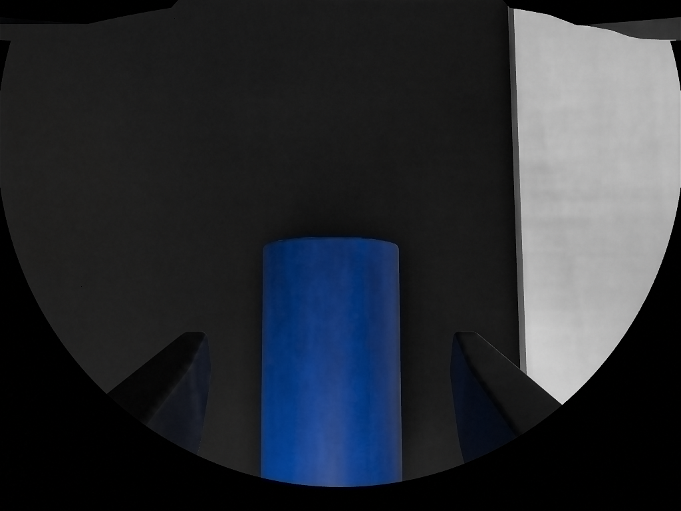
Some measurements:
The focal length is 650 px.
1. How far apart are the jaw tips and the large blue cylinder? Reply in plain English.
About 14 millimetres from the large blue cylinder.
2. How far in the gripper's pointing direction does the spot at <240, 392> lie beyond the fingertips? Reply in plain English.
About 32 millimetres along the axis.
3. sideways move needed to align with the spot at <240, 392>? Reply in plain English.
Approximately 25 millimetres to the left.
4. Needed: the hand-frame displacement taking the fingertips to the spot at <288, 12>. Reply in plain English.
It needs 13 millimetres to the left, 51 millimetres up and 92 millimetres forward.
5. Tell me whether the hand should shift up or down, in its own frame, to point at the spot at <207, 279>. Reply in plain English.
In gripper coordinates, pointing straight at the spot at <207, 279> requires the gripper to move down.
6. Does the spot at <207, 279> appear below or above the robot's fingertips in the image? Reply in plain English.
The spot at <207, 279> appears above the robot's fingertips in the image.
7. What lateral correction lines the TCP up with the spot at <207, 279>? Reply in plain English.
My estimate is 34 millimetres to the left.
